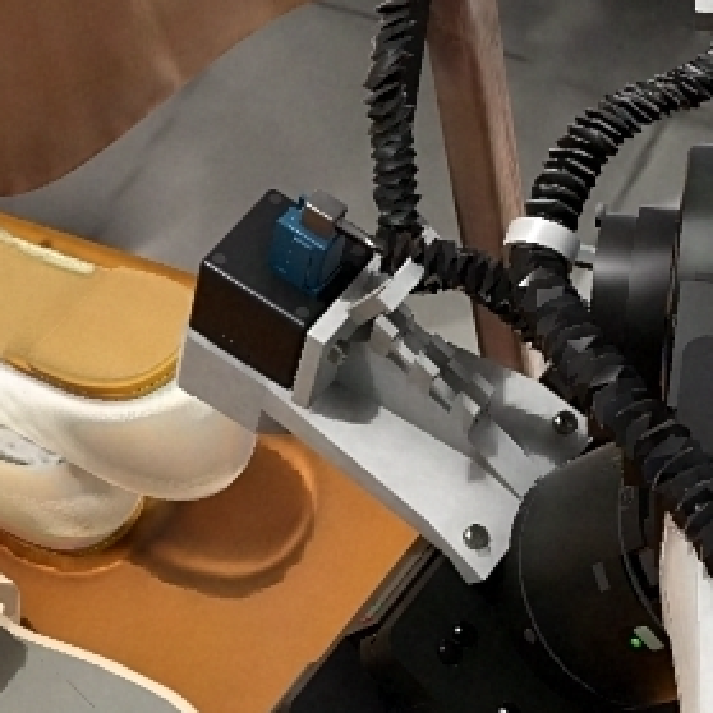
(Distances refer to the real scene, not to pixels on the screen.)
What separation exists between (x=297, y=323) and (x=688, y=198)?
0.14m

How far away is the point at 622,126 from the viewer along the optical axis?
1.415 feet

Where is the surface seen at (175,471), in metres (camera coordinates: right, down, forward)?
(-0.062, 0.039, 0.841)

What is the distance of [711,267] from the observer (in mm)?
393

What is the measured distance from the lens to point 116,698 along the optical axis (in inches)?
32.68

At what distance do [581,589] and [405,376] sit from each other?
6.2cm

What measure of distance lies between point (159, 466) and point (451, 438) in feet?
1.03

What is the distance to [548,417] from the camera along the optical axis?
550 mm

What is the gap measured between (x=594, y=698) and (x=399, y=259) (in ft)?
0.35

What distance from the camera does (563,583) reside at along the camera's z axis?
512mm

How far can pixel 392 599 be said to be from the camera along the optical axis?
52.9 centimetres

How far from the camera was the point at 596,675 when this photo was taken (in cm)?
51.9

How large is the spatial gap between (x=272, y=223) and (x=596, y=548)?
10.3 centimetres

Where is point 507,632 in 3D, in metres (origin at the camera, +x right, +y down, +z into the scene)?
(0.033, 0.060, 0.531)

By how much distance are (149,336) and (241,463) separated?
0.06m

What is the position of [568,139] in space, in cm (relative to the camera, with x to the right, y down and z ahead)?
(3.7, -3.8, 42.8)

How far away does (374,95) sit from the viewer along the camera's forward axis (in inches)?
20.17

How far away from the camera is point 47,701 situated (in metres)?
0.84
